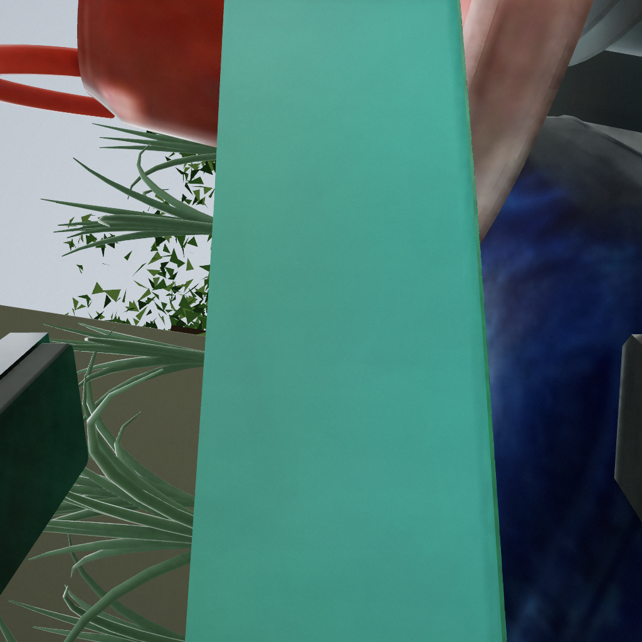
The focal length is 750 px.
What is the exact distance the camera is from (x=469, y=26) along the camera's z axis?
0.651 feet

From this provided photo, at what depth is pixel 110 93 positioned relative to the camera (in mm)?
497

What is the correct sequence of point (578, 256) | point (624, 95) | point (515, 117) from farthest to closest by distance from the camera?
point (624, 95), point (578, 256), point (515, 117)

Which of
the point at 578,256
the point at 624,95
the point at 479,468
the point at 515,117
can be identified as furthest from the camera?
the point at 624,95

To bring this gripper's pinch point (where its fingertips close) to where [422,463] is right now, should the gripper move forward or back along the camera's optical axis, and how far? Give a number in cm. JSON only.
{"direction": "back", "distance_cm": 2.0}

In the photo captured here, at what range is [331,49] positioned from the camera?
0.234ft

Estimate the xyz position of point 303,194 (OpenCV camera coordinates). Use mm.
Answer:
(-2, -11, 66)

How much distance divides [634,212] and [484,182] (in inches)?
2.42

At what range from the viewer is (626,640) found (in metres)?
0.225

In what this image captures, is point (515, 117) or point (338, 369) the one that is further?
point (515, 117)

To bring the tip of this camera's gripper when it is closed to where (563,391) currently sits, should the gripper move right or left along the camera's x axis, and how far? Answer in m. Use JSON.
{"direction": "right", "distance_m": 0.068}

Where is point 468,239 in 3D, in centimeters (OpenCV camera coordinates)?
(1.3, -0.7, 6.4)

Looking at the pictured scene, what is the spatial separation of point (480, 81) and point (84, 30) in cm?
35.7

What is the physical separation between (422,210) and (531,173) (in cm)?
26.0

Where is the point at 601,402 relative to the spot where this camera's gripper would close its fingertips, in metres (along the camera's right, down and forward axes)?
(0.076, 0.014, 0.130)

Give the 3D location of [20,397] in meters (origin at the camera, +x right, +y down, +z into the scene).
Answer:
(-0.026, 0.007, 0.065)

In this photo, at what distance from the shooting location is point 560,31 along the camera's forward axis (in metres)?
0.189

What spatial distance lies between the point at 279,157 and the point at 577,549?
0.191 m

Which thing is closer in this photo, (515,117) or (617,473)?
(617,473)

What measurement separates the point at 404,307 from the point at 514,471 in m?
0.186

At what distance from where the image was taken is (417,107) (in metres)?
0.069

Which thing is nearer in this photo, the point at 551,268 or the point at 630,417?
the point at 630,417

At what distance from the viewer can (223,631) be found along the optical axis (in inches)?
2.17

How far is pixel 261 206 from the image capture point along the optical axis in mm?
66

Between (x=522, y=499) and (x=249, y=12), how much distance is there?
0.192m

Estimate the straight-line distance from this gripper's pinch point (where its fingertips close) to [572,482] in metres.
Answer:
0.160

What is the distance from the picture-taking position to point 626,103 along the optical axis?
1.614 feet
